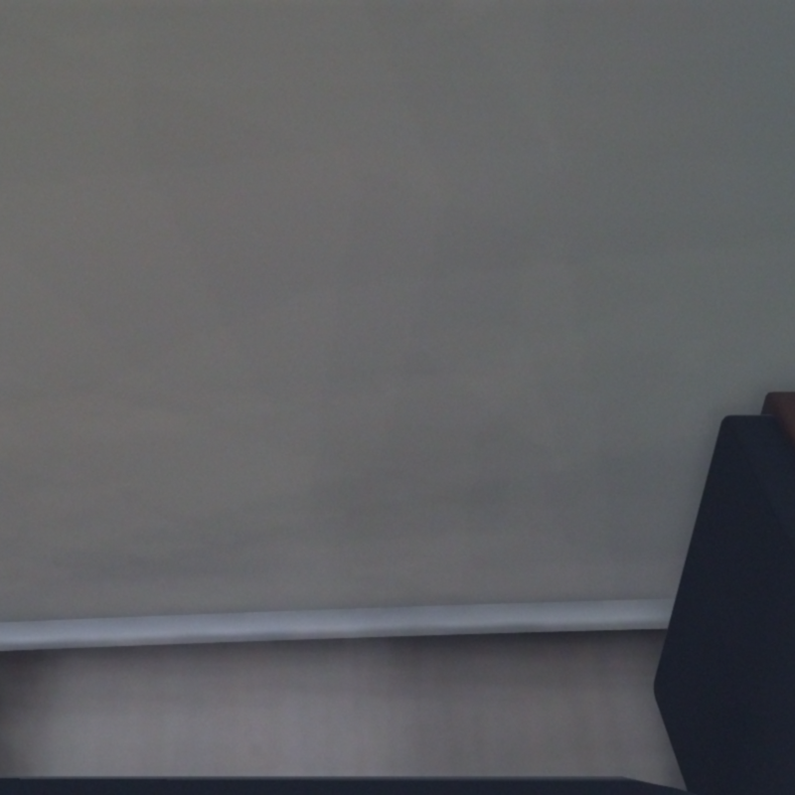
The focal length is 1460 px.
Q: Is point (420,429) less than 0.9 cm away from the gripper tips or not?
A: No
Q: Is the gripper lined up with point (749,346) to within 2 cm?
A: No
